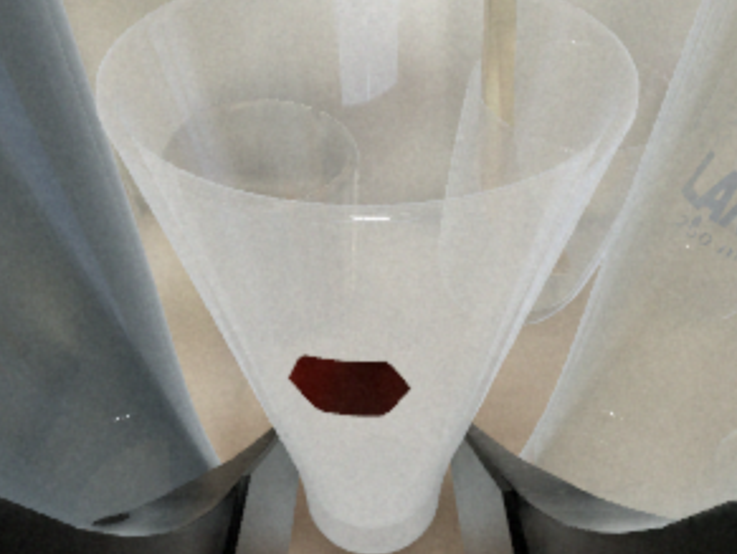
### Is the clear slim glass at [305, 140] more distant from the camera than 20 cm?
No.

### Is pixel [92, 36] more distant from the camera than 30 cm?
No.

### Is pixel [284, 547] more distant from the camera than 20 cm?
No.

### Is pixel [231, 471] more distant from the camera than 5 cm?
Yes.

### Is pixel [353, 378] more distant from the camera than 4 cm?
Yes.

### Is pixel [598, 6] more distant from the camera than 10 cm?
Yes.

